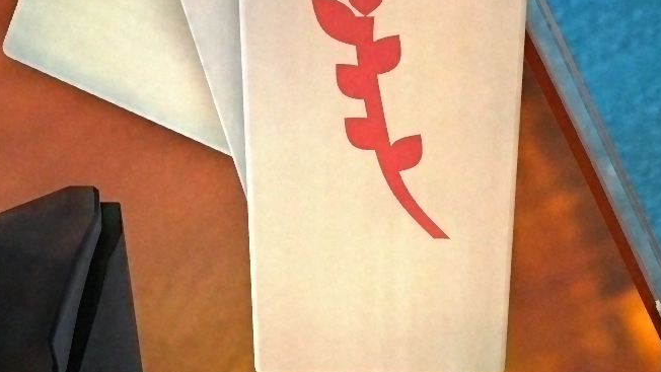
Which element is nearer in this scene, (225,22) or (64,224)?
(64,224)

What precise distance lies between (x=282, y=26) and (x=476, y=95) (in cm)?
2.2

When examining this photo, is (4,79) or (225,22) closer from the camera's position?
(225,22)

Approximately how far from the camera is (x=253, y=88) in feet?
0.388

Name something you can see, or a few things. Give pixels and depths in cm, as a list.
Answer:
- rectangular block (379, 15): 11.5 cm

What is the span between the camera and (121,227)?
0.342 feet

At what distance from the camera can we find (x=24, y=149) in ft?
0.560

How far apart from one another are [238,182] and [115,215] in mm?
66

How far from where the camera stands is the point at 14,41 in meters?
0.148

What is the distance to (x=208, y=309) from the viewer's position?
180mm

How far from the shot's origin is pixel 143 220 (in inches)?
6.87

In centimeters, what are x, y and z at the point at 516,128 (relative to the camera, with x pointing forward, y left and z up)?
(11.9, -2.0, 0.6)

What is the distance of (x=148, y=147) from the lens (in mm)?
170

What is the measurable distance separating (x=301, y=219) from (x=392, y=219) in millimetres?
10

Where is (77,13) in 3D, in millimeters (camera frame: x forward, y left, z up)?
(146, 32, 22)

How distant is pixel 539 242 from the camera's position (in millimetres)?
173

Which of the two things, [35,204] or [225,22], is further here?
[225,22]

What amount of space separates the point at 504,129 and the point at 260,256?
0.101 ft
